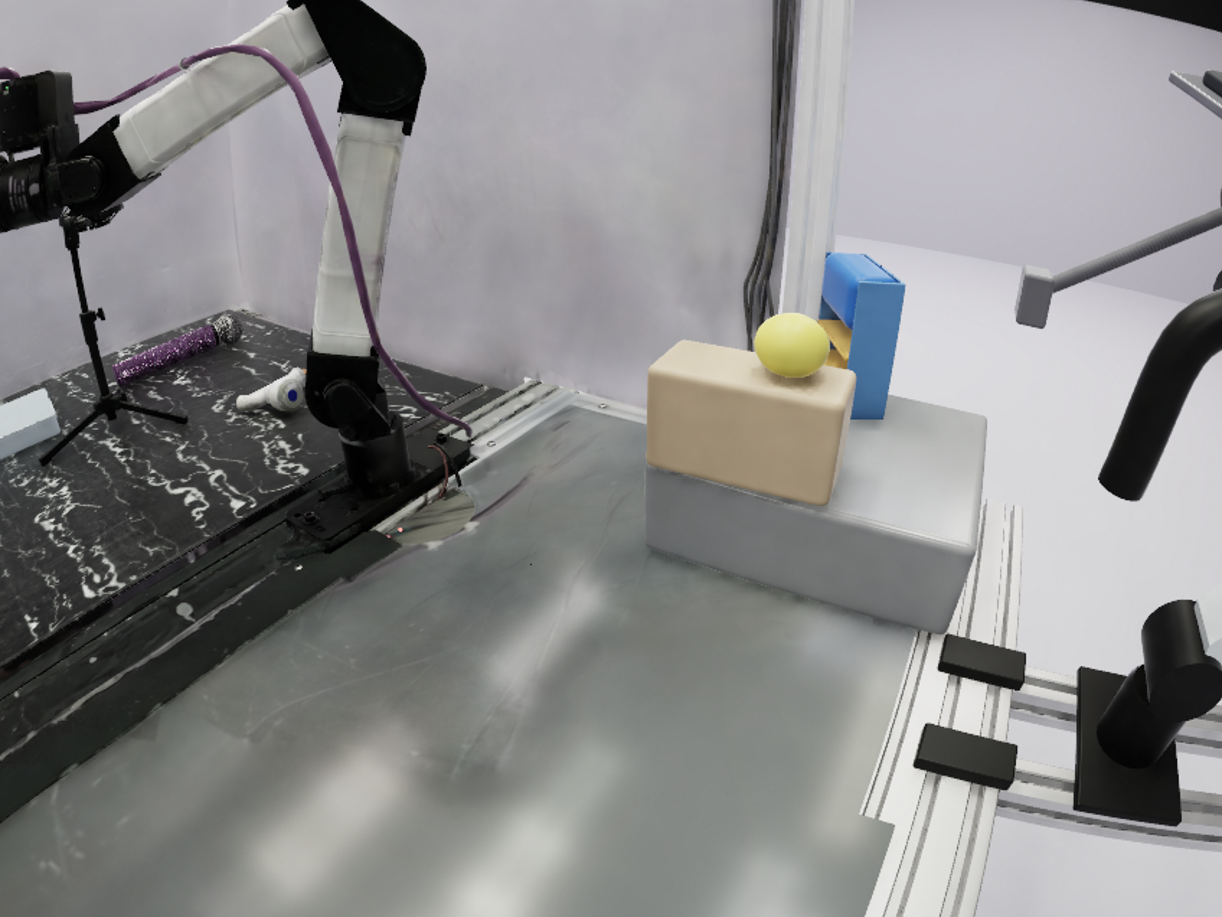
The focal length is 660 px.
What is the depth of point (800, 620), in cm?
46.3
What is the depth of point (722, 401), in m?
0.447
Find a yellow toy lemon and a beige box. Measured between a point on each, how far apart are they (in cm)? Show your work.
Yellow toy lemon: at (796, 356), depth ≈ 42.6 cm
Beige box: at (722, 423), depth ≈ 45.3 cm
Gap in the image plane ≈ 6.4 cm
Depth gap = 45.3 − 42.6 = 2.7 cm
Total distance = √(gap in the image plane² + depth gap²) = √(6.4² + 2.7²) = 6.9 cm
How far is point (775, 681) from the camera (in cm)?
40.8
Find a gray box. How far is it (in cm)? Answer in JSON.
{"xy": [884, 495], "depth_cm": 46.6}
